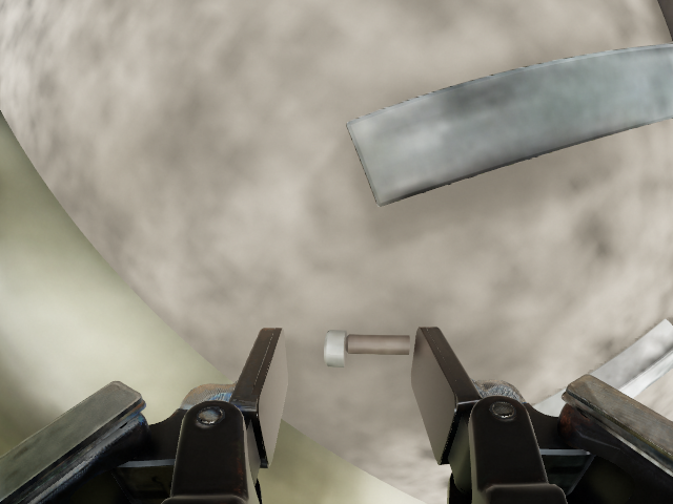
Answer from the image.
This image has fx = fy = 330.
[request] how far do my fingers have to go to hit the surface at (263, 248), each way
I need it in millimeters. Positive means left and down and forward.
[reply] (27, -32, 7)
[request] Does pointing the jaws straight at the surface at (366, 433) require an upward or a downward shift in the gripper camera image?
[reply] down
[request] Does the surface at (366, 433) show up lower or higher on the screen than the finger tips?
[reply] lower
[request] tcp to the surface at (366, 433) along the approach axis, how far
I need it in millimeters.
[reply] 14
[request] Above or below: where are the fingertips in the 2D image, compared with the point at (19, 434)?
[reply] above
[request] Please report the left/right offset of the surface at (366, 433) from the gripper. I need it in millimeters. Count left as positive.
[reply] -9
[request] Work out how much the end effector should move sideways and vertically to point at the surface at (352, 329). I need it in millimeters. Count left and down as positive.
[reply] (-1, -5)
